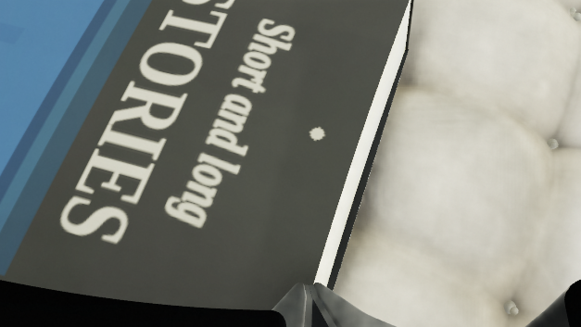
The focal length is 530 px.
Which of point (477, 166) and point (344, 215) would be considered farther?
point (477, 166)

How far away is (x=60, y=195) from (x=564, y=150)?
0.182 meters

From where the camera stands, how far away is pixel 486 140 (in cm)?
20.1

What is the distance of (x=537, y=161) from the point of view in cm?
19.3

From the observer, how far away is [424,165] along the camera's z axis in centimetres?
20.1

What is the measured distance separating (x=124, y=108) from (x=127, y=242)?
0.043 metres

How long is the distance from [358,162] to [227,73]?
51mm

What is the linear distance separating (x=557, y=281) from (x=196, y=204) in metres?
0.126

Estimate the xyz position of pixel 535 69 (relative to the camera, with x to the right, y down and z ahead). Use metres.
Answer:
(0.094, -0.036, 0.202)

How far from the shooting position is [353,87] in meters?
0.162

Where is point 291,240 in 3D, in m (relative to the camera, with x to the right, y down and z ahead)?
(0.000, 0.021, 0.145)

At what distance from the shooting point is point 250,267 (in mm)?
143

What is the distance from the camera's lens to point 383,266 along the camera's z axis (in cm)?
18.7

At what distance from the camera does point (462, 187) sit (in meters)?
0.197

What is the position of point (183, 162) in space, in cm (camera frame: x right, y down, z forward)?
(-3.2, 0.0, 15.6)

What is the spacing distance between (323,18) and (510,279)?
111 mm

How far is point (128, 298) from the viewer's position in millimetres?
142

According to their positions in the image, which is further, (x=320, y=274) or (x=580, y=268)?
(x=580, y=268)

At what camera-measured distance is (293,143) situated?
0.512 feet

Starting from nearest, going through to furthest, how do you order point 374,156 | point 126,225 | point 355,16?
1. point 126,225
2. point 355,16
3. point 374,156

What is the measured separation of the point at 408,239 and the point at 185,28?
0.352 ft

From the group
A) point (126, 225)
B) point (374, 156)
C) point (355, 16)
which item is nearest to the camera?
point (126, 225)

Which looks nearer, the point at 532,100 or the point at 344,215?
the point at 344,215
